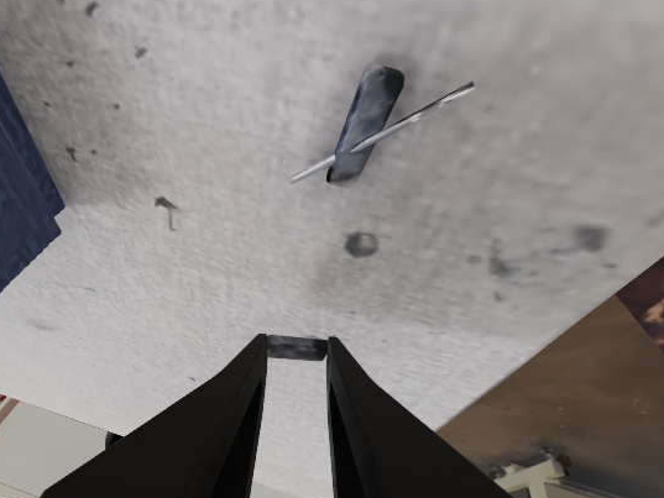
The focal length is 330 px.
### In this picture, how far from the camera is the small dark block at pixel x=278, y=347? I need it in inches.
4.3

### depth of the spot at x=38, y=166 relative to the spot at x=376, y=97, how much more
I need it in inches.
1.1

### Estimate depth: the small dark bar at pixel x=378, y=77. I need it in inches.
2.7

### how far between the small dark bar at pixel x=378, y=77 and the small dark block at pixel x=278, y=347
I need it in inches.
3.3

